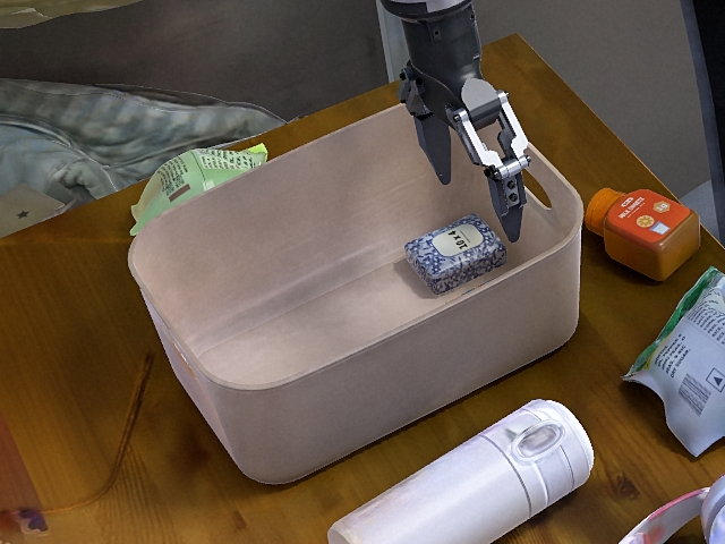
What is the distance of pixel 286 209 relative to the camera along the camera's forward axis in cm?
148.9

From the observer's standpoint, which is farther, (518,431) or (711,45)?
(711,45)

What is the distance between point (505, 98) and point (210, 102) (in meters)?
0.655

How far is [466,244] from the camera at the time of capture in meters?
1.508

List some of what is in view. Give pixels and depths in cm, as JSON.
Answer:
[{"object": "orange square bottle", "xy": [634, 223], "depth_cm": 148.2}, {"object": "white thermos bottle", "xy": [437, 511], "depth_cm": 128.1}]

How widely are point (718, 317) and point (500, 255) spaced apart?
0.694ft

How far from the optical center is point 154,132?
188.1cm

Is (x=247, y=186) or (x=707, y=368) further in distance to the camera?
(x=247, y=186)

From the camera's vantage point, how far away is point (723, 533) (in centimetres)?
124.1

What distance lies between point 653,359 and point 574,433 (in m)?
0.097

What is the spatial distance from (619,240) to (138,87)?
0.605 meters

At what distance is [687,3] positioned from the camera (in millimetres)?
1788

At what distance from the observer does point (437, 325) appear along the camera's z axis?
1.342m

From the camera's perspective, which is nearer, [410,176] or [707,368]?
[707,368]

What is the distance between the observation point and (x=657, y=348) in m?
1.380

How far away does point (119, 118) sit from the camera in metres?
1.876

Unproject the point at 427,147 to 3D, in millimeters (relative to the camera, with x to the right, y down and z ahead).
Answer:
(47, -90, 1426)

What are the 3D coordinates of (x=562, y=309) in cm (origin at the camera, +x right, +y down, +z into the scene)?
(14.3, 2.7, 141.4)
